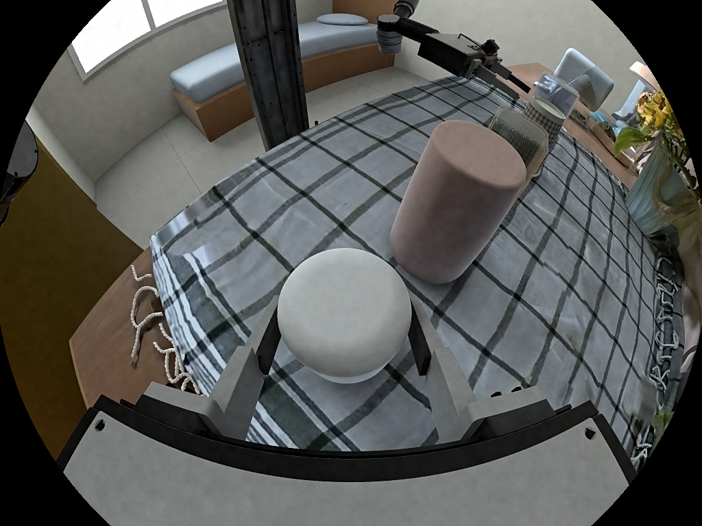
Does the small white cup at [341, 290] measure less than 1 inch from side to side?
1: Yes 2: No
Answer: 2: No
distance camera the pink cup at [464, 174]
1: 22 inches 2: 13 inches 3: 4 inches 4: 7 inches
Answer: 3: 4 inches
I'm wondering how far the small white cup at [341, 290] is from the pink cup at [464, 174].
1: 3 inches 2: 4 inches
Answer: 1: 3 inches
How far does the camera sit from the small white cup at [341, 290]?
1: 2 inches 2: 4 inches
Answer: 2: 4 inches
